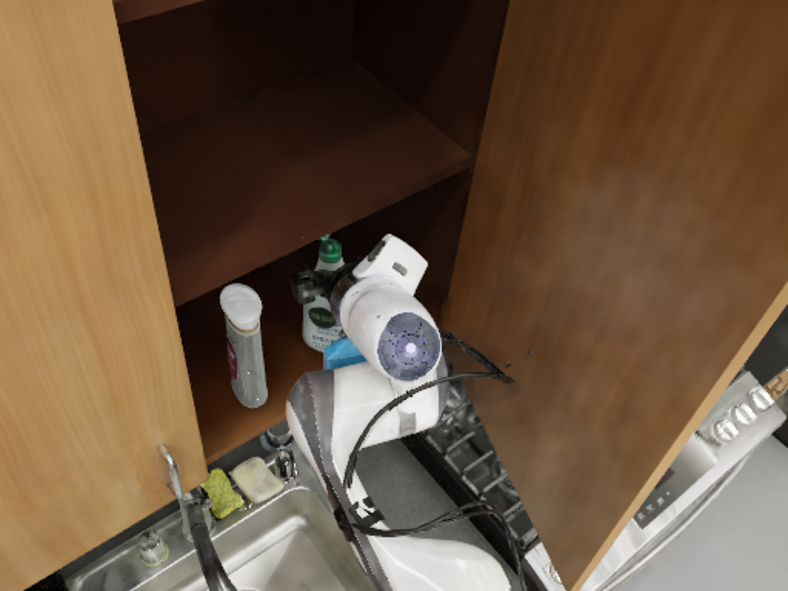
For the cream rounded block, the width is 0.07 m.
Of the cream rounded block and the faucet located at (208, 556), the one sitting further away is the cream rounded block.
